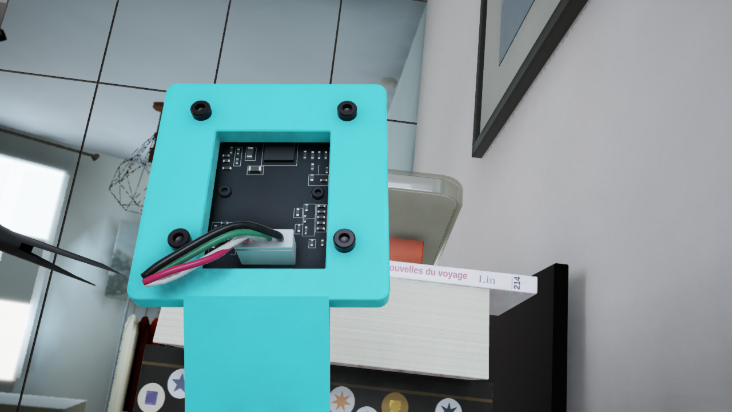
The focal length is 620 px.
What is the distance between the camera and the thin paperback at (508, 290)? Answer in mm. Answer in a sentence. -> The distance between the camera and the thin paperback at (508, 290) comes out to 318 mm.
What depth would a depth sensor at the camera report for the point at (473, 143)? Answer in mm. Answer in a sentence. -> The point at (473, 143) sits 1155 mm from the camera.
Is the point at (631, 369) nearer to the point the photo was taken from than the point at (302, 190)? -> nope
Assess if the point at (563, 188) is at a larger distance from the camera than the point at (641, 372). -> yep
